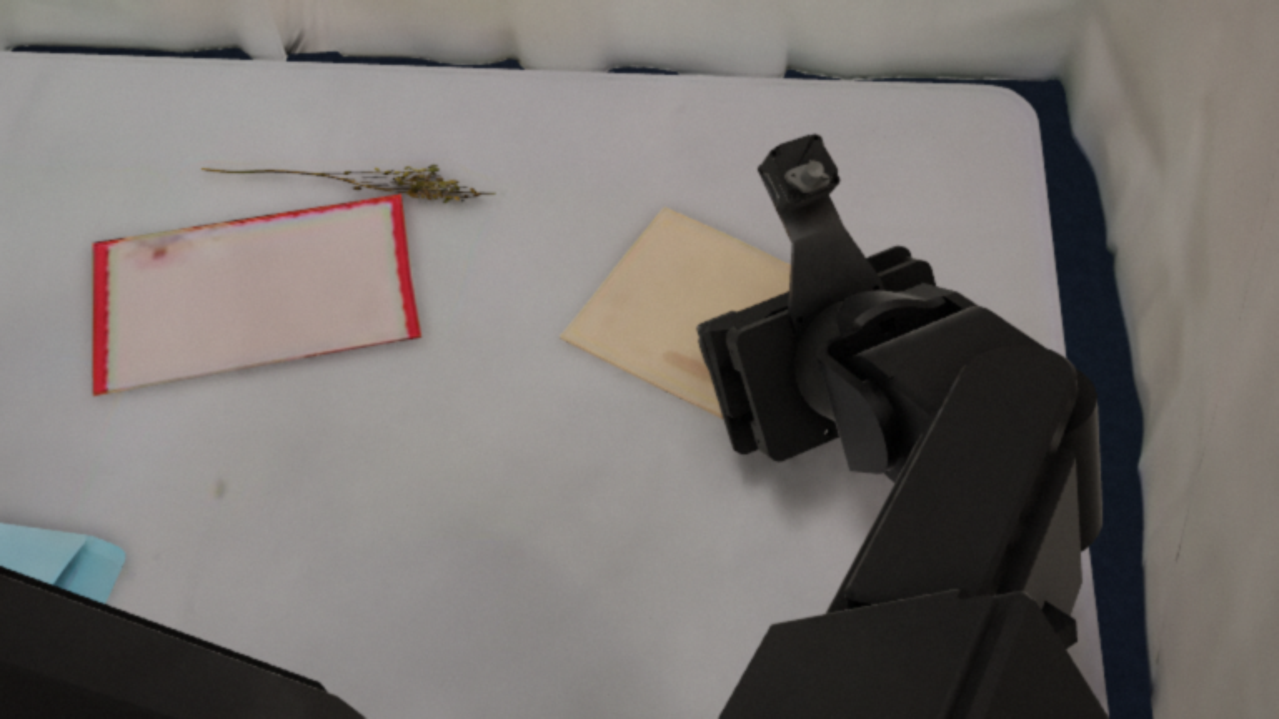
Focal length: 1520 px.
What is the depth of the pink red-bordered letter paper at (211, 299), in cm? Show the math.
True span ≈ 17.1 cm
Edge pixels: (91, 319), (411, 268)
Span in the image = √((411 − 91)² + (319 − 268)²) = 324 px
Depth = focal length × true span ÷ span in the image = 1520 × 17.1 ÷ 324 = 80.2 cm
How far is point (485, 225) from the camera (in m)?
0.851
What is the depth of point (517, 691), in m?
0.679
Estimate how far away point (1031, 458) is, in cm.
51.4
